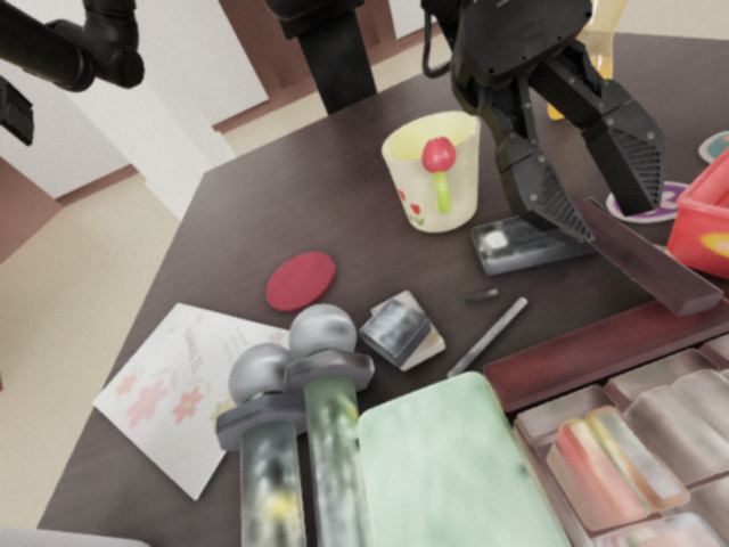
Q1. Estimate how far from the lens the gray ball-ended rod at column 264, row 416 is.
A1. 189mm

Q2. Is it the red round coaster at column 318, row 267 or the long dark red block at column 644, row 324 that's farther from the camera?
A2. the red round coaster

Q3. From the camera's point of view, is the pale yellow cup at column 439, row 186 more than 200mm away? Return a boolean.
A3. true

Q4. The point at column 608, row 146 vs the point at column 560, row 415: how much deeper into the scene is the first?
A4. 62mm

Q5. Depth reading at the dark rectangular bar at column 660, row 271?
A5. 181mm

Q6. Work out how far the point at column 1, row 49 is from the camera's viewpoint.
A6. 398mm

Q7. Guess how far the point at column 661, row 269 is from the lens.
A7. 182mm

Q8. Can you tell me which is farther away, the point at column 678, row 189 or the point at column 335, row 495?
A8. the point at column 678, row 189

